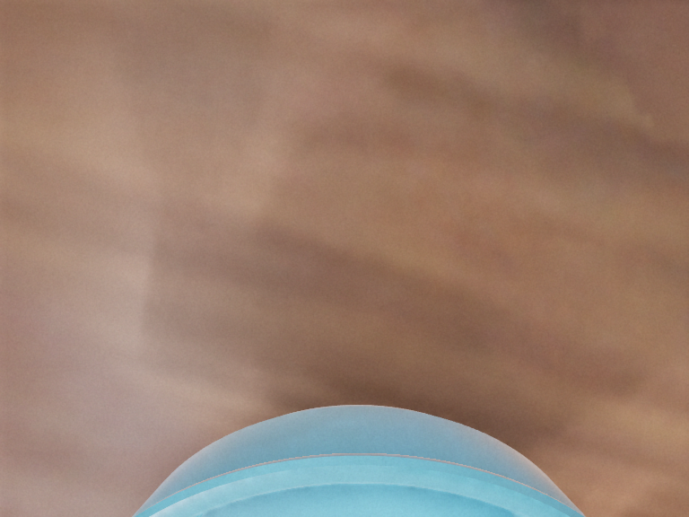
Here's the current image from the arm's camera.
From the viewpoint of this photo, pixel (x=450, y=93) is 8 centimeters away.
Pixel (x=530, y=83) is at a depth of 8 centimeters.
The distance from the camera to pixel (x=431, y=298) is 9 centimeters.
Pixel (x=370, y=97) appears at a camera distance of 8 centimeters.
